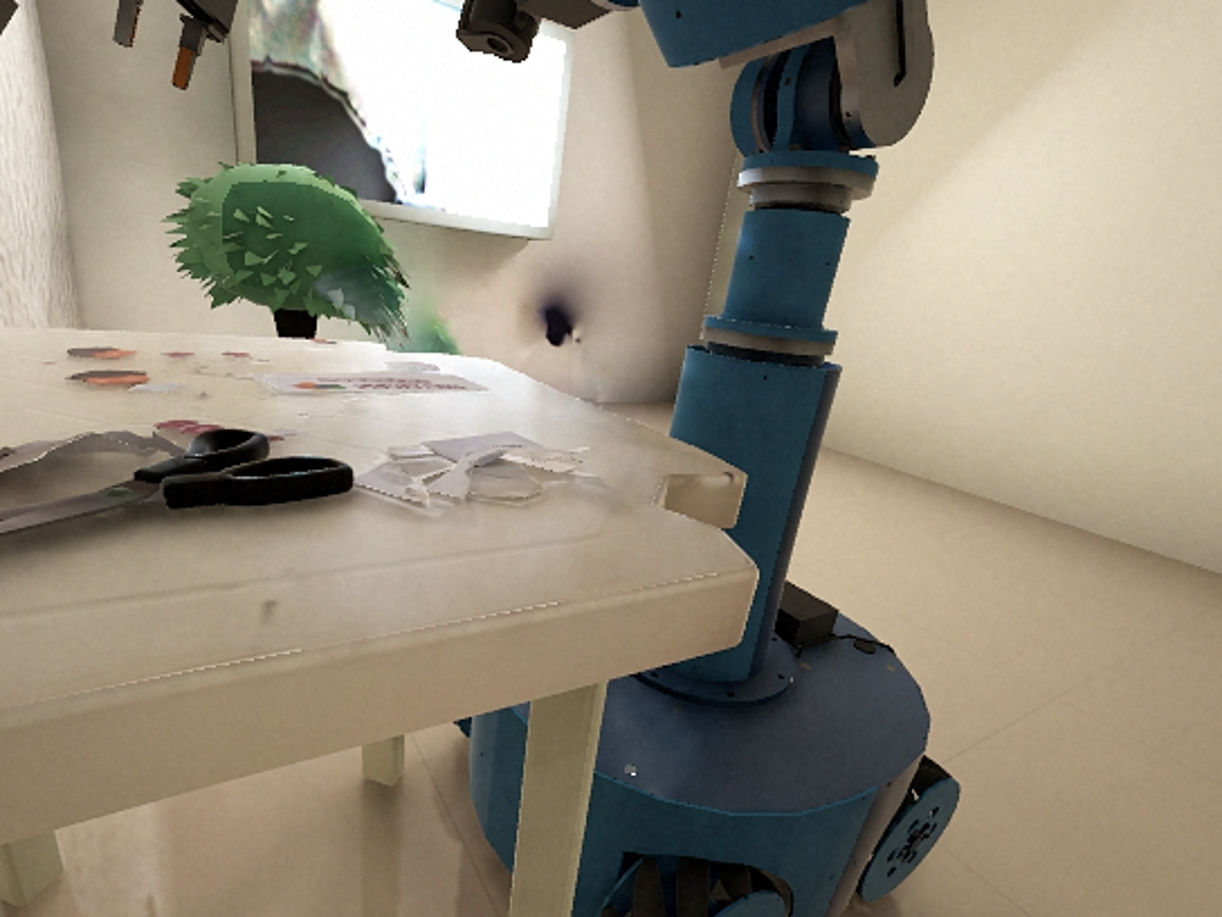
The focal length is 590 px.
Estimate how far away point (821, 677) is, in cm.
73.8
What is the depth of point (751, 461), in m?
0.605
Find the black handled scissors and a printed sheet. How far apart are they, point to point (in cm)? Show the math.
Black handled scissors: at (212, 457), depth ≈ 24.7 cm
Printed sheet: at (461, 385), depth ≈ 50.7 cm
Offset in the image plane ≈ 11.4 cm
Depth offset = 50.7 - 24.7 = 26.0 cm
Straight-line distance = sqrt(offset in the image plane^2 + depth offset^2) = sqrt(11.4^2 + 26.0^2) = 28.4 cm
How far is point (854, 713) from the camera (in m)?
0.679
